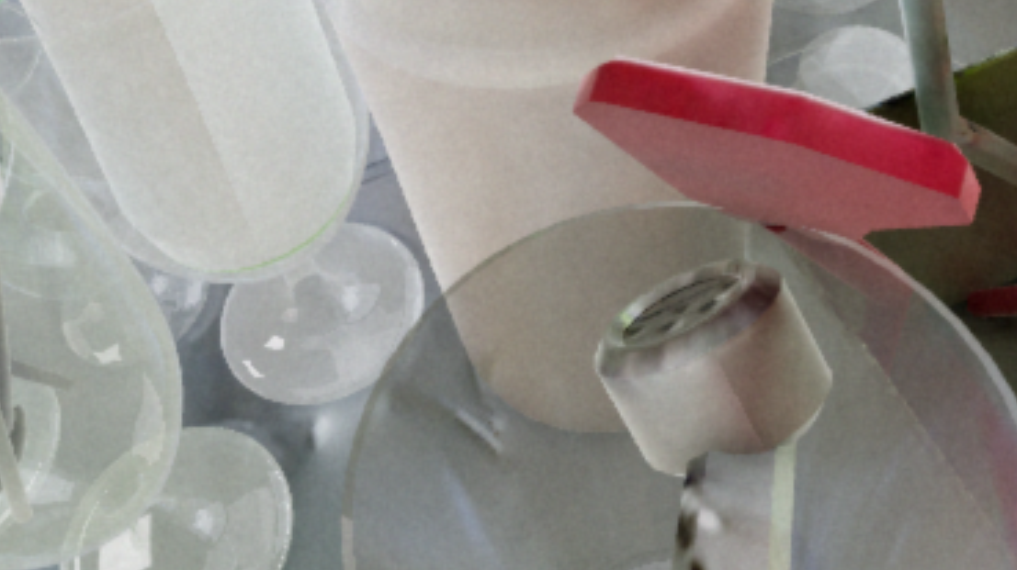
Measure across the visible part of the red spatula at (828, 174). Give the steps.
Real span ~ 5.0 cm
Edge pixels: (576, 91), (971, 222)
Span in the image = sqrt((971 - 576)**2 + (222 - 91)**2) = 416 px
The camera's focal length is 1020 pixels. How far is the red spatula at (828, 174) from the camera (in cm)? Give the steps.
Depth = focal length * real span / span in the image = 1020 * 5.0 / 416 = 12.3 cm
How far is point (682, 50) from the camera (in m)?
0.197
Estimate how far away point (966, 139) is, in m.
0.234
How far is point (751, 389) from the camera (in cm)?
15.4
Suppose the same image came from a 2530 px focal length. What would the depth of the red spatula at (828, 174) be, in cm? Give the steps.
Depth = focal length * real span / span in the image = 2530 * 5.0 / 416 = 30.4 cm
